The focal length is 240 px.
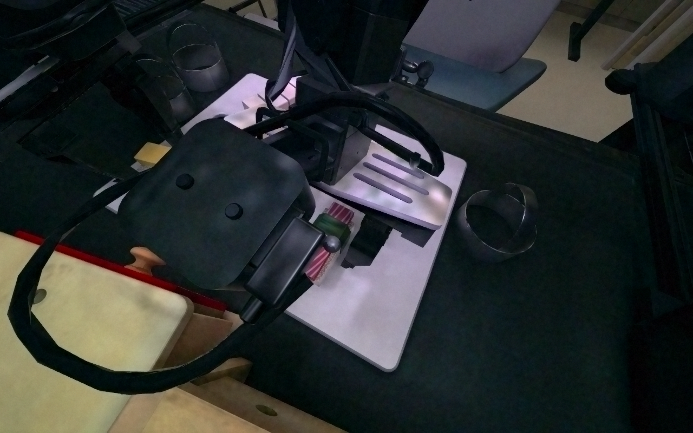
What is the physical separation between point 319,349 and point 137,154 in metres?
0.275

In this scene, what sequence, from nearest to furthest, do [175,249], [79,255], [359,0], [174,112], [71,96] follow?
[175,249], [359,0], [79,255], [71,96], [174,112]

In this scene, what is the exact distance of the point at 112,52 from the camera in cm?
21.1

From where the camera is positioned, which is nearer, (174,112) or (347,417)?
(347,417)

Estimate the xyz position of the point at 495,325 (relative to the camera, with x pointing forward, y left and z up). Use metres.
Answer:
(0.240, -0.149, -0.109)

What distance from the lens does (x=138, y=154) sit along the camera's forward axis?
10.08 inches

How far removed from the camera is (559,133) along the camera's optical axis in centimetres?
38.4

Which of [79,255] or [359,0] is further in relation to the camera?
[79,255]

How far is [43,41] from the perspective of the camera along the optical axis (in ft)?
0.373

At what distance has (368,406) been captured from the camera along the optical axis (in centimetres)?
20.3

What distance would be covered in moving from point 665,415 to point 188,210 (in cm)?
36.3

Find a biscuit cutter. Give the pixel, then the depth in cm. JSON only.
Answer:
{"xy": [463, 234], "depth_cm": 26.7}

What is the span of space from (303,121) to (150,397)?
0.422 ft

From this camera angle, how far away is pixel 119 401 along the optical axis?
10.7 cm

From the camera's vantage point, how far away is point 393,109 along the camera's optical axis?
0.261ft

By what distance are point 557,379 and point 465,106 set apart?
377mm

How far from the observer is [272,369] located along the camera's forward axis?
0.210 metres

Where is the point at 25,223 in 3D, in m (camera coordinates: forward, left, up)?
(0.253, 0.339, -0.008)
